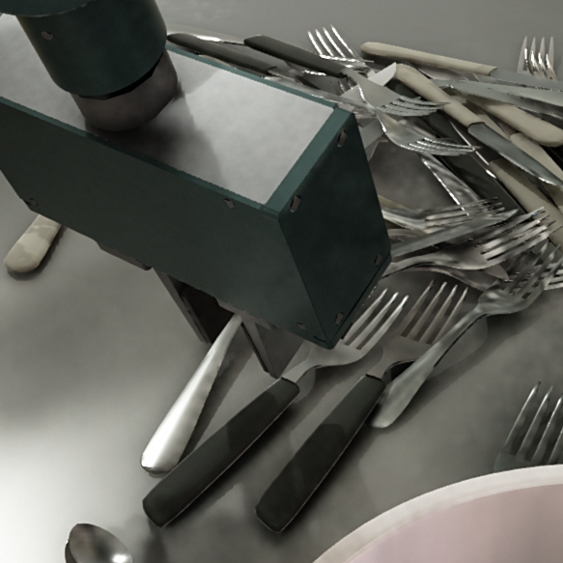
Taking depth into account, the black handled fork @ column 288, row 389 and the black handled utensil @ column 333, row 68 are 31 centimetres apart.
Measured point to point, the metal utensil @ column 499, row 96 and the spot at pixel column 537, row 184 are 9 centimetres apart.
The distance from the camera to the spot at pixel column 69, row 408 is 54 centimetres.
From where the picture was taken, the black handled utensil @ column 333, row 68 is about 78 centimetres away.
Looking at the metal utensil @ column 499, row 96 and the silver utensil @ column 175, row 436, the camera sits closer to the silver utensil.
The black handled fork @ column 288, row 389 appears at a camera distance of 54 centimetres.
